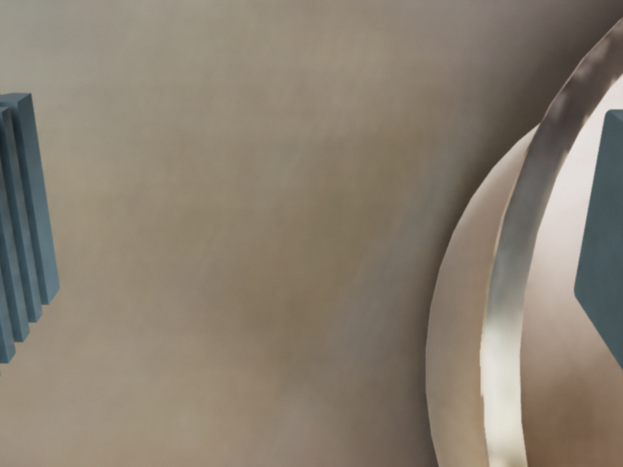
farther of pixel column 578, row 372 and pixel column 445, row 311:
Pixel column 578, row 372
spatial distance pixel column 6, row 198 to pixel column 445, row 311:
106 millimetres
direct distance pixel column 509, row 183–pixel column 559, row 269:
63 millimetres
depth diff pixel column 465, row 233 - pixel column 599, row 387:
-34 millimetres
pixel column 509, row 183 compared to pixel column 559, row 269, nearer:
Pixel column 509, row 183
